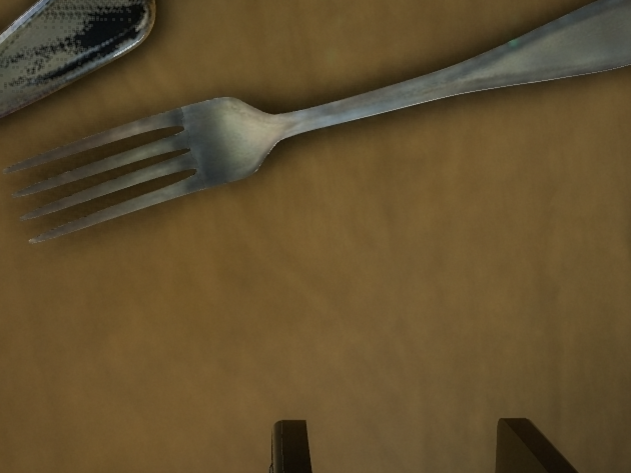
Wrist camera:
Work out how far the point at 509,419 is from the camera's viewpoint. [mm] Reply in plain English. Estimated at 162 mm.
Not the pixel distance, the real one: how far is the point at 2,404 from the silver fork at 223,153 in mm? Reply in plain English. Straight line: 107 mm.
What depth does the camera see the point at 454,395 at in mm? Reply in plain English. It's 259 mm away.
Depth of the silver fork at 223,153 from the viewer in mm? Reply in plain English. Depth: 223 mm.
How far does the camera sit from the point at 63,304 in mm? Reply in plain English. 227 mm from the camera.
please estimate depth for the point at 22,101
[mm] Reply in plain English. Roughly 208 mm from the viewpoint.
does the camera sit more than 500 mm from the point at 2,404 Nope.
